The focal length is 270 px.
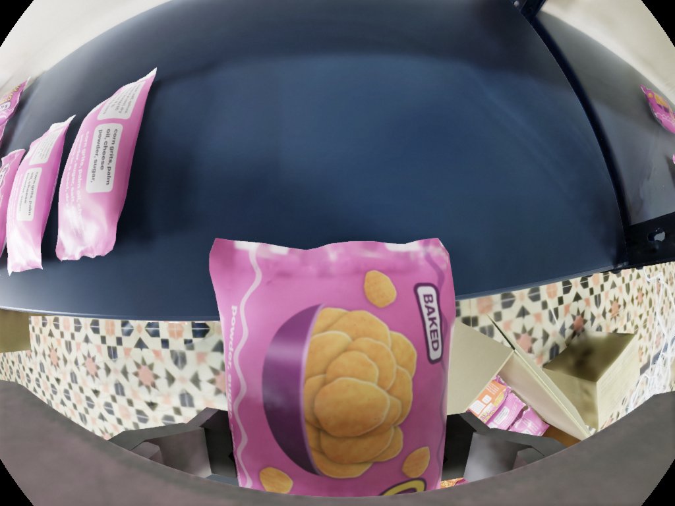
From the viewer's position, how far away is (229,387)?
6.4 cm

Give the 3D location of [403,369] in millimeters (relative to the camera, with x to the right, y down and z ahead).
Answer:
(15, 26, 56)

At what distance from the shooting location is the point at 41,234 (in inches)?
4.55

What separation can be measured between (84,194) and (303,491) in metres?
0.175

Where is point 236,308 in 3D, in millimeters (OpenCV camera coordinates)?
(-28, 15, 72)

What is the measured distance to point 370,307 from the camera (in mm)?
65

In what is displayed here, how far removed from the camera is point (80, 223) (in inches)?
4.31

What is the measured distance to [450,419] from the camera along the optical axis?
7.1 centimetres

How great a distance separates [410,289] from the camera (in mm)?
71

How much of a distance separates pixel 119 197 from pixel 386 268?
0.483 feet

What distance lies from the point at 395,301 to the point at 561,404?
1.663ft

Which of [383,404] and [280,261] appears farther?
[280,261]

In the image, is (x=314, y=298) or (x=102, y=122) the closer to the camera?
(x=314, y=298)

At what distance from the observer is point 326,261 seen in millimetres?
75

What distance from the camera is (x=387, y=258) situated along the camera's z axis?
76 mm

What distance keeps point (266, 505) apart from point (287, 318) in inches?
1.73

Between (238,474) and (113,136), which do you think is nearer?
(238,474)
